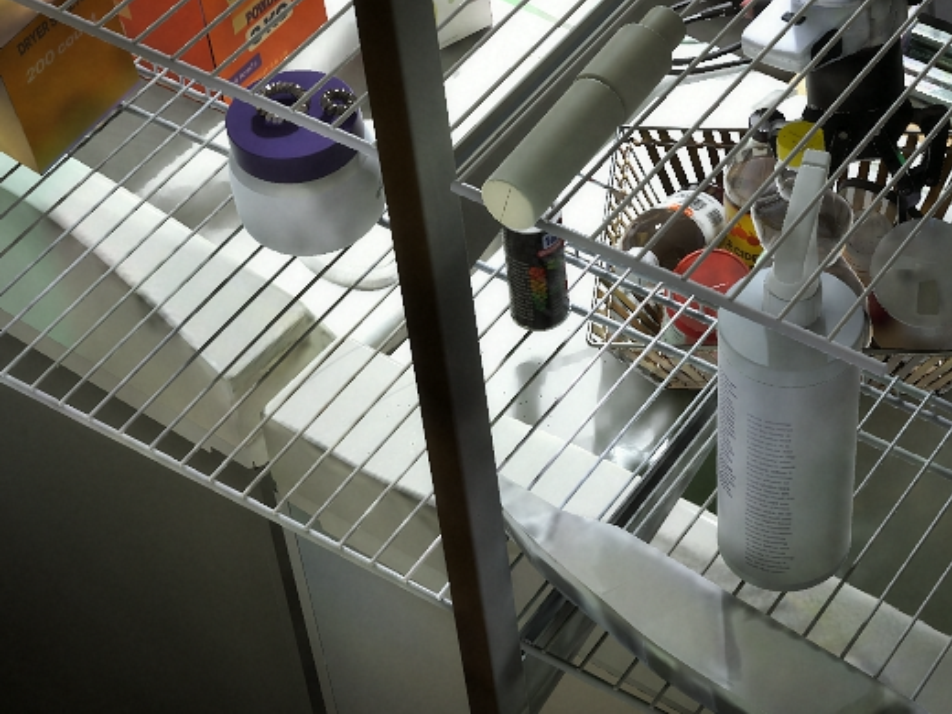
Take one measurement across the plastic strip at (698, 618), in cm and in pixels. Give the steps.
True span ≈ 6.2 cm
Edge pixels: (663, 678), (718, 585)
Apparent span = √((718 − 663)² + (678 − 585)²) = 108 px
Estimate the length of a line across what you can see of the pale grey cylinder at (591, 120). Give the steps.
True span ≈ 2.9 cm
Edge pixels: (563, 95), (610, 137)
Apparent span = √((610 − 563)² + (137 − 95)²) = 63 px
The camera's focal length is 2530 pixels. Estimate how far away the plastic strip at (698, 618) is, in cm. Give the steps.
Distance = focal length × true span / apparent span = 2530 × 6.2 / 108 = 145.2 cm
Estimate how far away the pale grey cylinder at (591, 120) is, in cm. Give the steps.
Distance = focal length × true span / apparent span = 2530 × 2.9 / 63 = 116.5 cm
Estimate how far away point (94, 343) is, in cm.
205.2
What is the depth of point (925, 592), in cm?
189.0
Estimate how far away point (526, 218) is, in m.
1.162
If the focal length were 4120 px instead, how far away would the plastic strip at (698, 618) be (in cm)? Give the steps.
Distance = focal length × true span / apparent span = 4120 × 6.2 / 108 = 236.5 cm
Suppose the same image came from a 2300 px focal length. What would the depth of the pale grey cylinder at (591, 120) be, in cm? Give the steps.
Distance = focal length × true span / apparent span = 2300 × 2.9 / 63 = 105.9 cm
